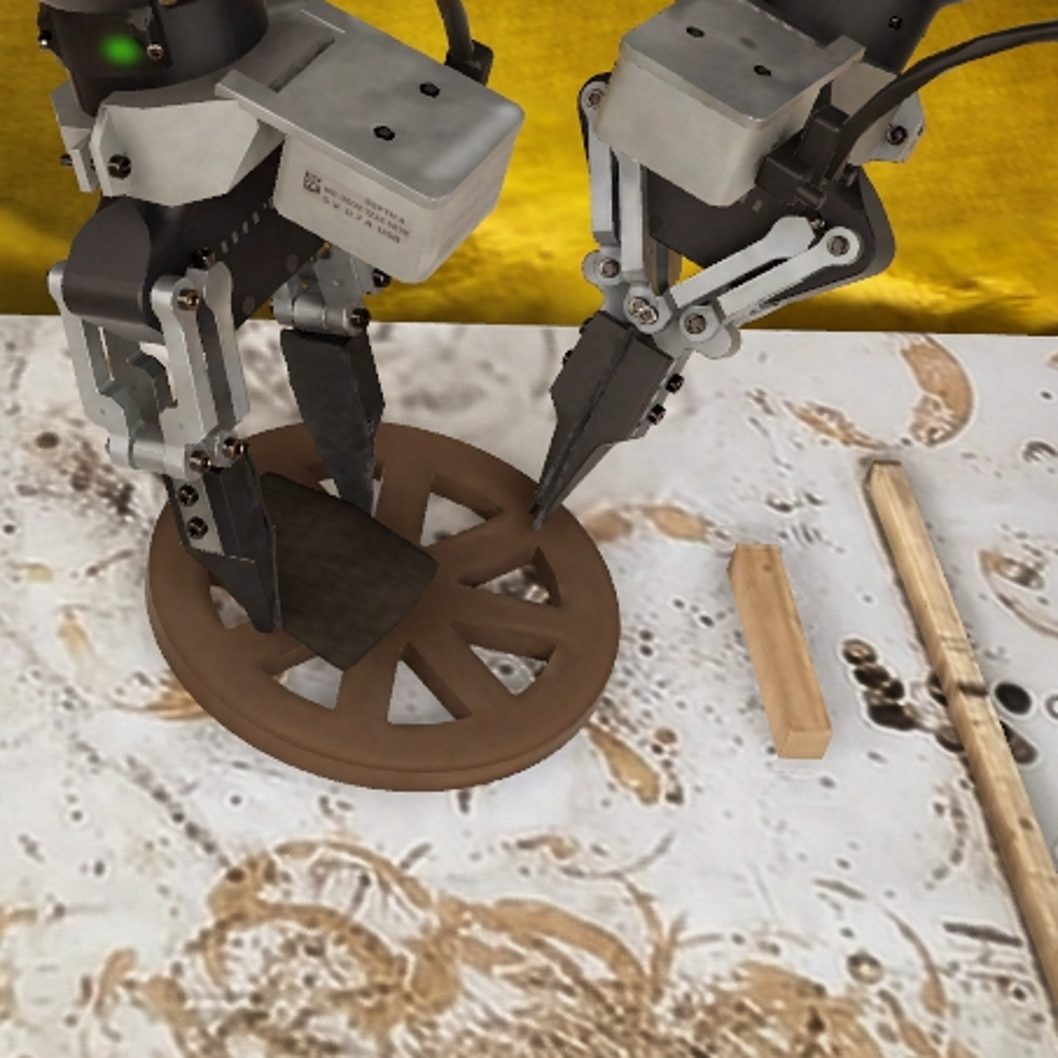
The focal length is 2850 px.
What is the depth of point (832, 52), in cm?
71.6
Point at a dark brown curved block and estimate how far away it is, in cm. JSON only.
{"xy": [325, 545], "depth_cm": 75.3}
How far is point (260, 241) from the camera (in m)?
0.69
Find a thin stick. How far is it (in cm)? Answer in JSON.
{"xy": [1010, 811], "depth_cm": 75.3}
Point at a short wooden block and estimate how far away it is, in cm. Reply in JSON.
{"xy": [795, 683], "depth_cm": 76.8}
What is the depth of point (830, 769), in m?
0.76
